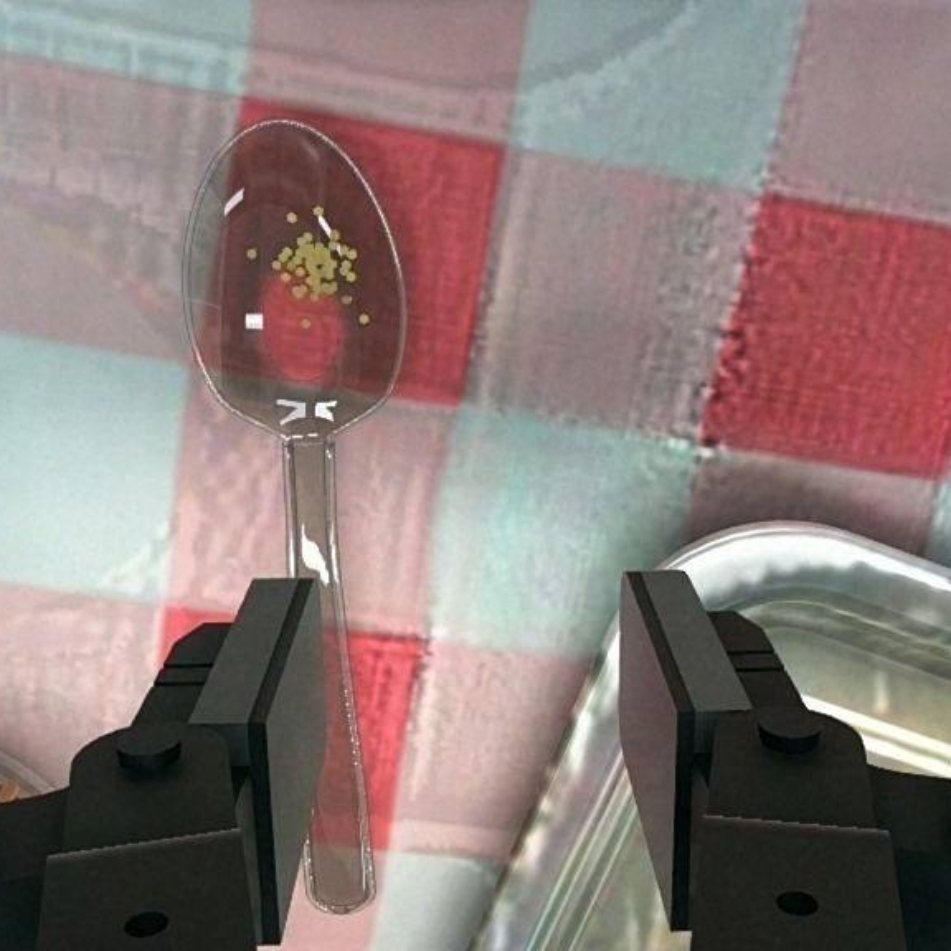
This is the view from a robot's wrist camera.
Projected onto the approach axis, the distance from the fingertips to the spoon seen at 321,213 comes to 69 mm.
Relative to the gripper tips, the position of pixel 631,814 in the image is lower.
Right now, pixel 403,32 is 100 mm from the gripper tips.
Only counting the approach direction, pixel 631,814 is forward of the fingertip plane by 73 mm.
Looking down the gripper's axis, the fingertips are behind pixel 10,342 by 73 mm.
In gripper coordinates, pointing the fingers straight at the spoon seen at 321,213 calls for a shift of 21 mm left and 42 mm up.
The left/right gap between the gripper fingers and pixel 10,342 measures 69 mm left.
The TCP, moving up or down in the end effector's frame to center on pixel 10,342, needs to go 22 mm up.
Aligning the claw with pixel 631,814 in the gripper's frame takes 27 mm right and 62 mm down.
